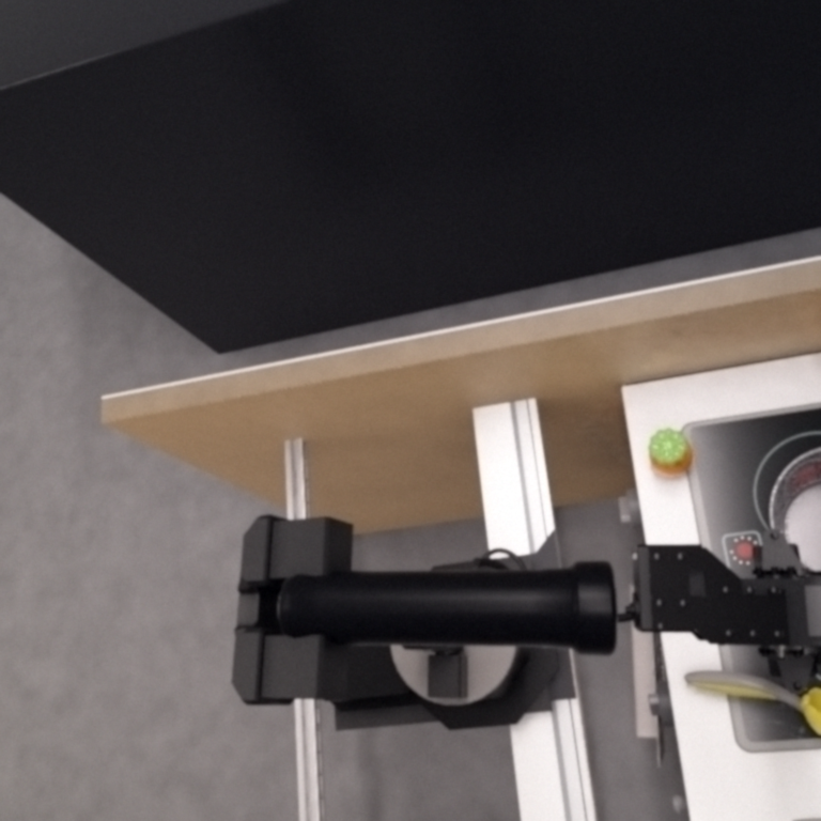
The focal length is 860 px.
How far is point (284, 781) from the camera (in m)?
1.36
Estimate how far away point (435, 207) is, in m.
1.23
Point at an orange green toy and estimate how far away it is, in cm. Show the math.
Location: (671, 454)
Endpoints: (648, 456), (691, 447)
Apparent size = sqrt((691 - 648)^2 + (456 - 447)^2) = 44 px
True size ≈ 3.9 cm
Depth = focal length * true size / apparent size = 860 * 3.9 / 44 = 76.2 cm
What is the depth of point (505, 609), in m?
0.45
